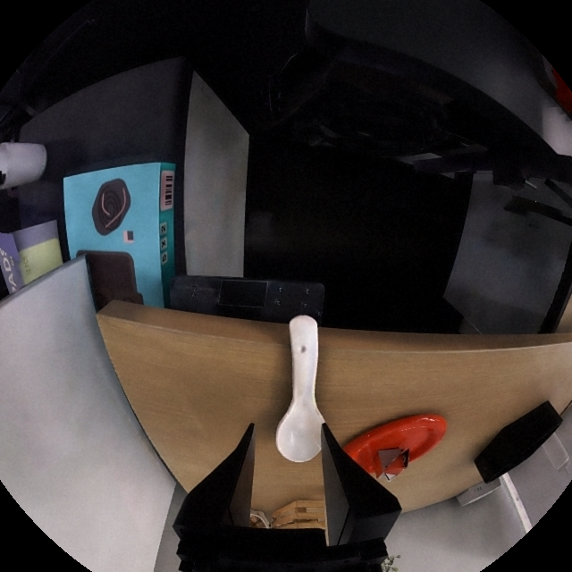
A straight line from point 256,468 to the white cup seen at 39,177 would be 55.5 centimeters long.
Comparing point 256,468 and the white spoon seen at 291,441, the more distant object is point 256,468.
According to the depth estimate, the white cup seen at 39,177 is 20.9 centimeters from the camera.
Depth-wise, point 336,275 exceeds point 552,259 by 54.8 centimeters.
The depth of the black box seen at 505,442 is 21.6 centimeters.
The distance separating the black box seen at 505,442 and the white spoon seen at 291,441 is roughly 39.4 centimeters.
